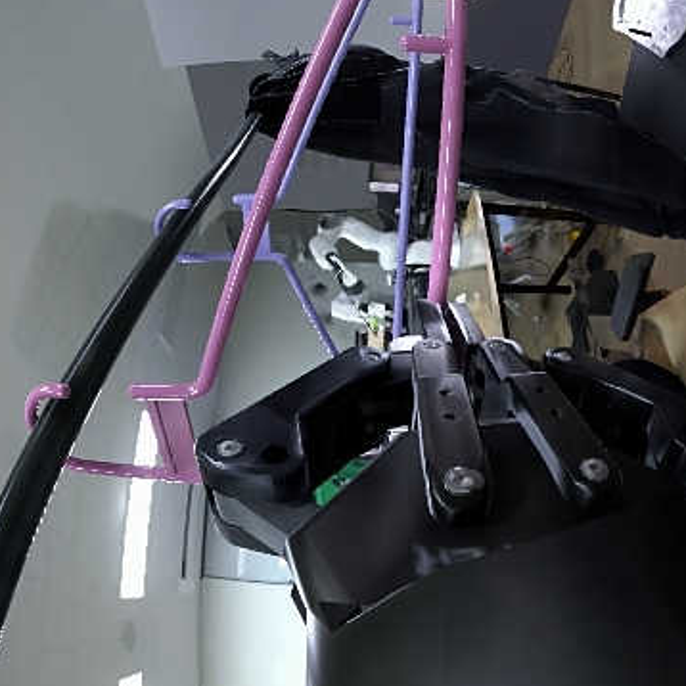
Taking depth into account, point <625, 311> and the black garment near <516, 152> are 67.2 centimeters apart.
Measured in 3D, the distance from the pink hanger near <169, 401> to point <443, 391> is 12.9 centimeters.
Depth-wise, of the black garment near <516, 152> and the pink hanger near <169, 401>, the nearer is the pink hanger.
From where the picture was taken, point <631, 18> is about 64.5 centimeters away.
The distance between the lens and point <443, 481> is 7.5 centimeters.
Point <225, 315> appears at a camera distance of 16.4 centimeters.
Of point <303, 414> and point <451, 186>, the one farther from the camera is point <451, 186>.
